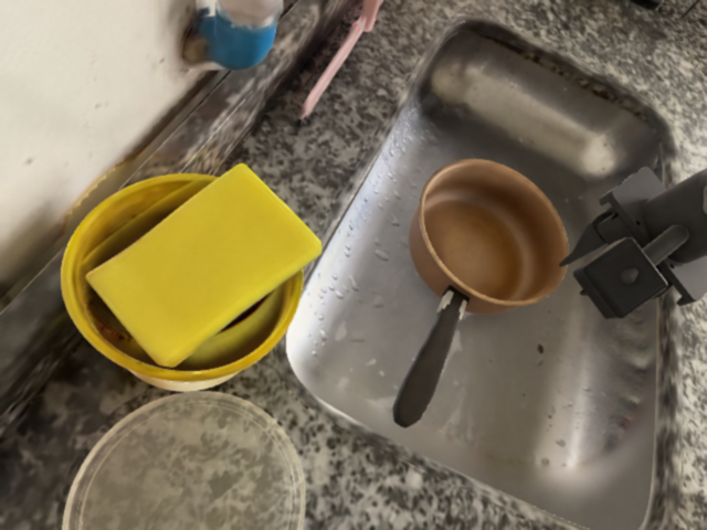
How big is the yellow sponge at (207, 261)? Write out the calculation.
Real span ≈ 10.4 cm
Opposite edges: (123, 325), (284, 203)
Span in the image = √((284 - 123)² + (325 - 203)²) = 202 px
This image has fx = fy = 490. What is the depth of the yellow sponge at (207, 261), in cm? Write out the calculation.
Distance from the camera = focal length × real span / span in the image = 490 × 10.4 / 202 = 25.2 cm
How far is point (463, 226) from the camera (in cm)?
61.7
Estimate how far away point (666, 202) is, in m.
0.361
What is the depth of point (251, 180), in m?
0.279
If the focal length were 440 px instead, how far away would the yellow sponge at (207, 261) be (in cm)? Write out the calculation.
Distance from the camera = focal length × real span / span in the image = 440 × 10.4 / 202 = 22.7 cm
